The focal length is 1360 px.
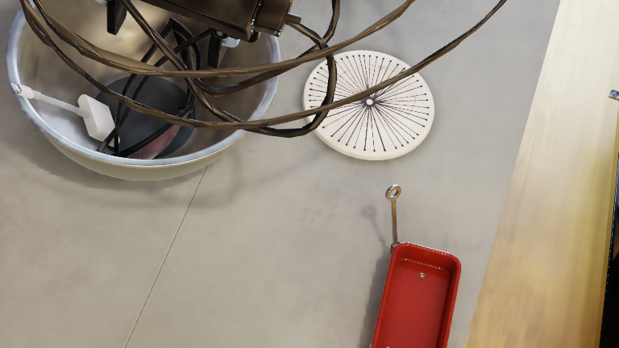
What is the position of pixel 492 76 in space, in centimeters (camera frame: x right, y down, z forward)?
(14.9, -7.9, 110.4)

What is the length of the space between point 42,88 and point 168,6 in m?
0.259

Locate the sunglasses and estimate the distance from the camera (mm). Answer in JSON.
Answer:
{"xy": [164, 140], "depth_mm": 992}

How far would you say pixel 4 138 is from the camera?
3.324 ft

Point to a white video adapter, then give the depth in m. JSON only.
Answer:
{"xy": [96, 125], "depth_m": 0.996}

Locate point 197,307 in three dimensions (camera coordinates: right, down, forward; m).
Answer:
(-0.078, 0.094, 0.954)

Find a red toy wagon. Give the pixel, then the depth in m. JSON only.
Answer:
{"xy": [412, 268], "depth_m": 0.961}

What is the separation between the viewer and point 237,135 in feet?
3.103

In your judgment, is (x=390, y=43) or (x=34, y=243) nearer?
(x=34, y=243)

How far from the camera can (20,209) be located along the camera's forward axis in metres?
0.981

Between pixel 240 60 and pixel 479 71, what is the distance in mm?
203

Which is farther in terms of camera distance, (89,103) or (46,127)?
(89,103)

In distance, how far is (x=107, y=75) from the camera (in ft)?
3.457

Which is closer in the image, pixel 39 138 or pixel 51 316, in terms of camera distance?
pixel 51 316

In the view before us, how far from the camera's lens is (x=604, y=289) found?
175.4 cm

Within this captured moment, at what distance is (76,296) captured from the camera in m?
0.947

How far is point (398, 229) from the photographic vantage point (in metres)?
1.010

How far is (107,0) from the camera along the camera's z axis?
92.7cm

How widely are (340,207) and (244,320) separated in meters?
0.121

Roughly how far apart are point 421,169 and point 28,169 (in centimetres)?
29.6
